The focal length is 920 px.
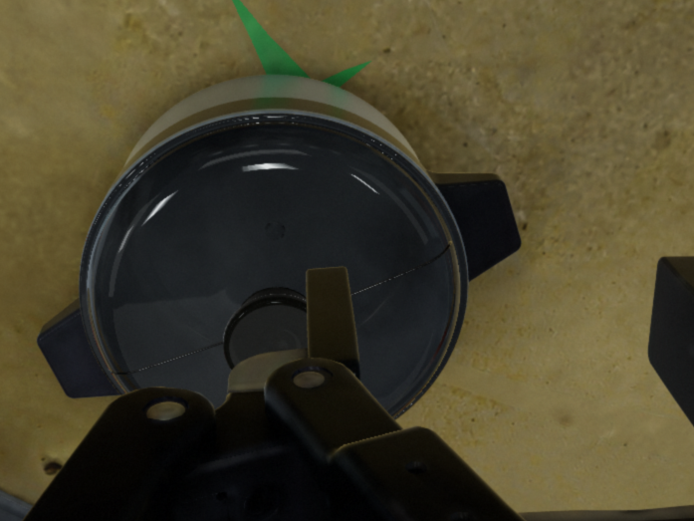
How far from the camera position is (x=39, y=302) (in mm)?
356

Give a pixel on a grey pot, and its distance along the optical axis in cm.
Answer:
[500,239], 29.6 cm

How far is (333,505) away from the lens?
10.3cm

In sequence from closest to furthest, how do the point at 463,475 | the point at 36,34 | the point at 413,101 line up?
the point at 463,475 < the point at 36,34 < the point at 413,101

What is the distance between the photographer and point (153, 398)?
4.57 inches

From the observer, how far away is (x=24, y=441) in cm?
38.2

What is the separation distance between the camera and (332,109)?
283 millimetres

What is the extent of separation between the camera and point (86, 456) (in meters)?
0.10

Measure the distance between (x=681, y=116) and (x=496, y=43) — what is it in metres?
0.08

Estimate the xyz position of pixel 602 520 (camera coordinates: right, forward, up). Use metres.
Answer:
(0.027, 0.098, -0.028)

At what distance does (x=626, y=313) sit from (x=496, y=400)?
65mm

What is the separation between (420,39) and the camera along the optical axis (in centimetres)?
32.5

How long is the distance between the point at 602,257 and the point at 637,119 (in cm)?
5.7

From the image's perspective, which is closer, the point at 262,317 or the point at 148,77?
the point at 262,317

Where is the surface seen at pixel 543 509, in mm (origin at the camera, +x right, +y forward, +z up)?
(90, 421, -114)

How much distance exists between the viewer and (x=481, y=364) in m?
0.39

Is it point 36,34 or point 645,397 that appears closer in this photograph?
point 36,34

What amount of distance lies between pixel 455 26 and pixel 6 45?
15.5 cm
